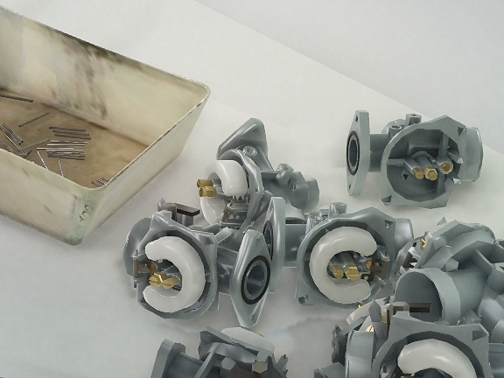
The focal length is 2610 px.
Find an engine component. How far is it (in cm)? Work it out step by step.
Position in the image: (355, 252)
Edges: (331, 306), (341, 201)
Size in pixels = sqrt((341 - 331)^2 + (306 - 201)^2) = 105 px
Physical size: about 5.9 cm
Depth = focal length * physical size / size in pixels = 2610 * 5.9 / 105 = 146.7 cm
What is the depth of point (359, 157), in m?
1.495
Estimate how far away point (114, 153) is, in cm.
154.9
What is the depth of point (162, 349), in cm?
133.8
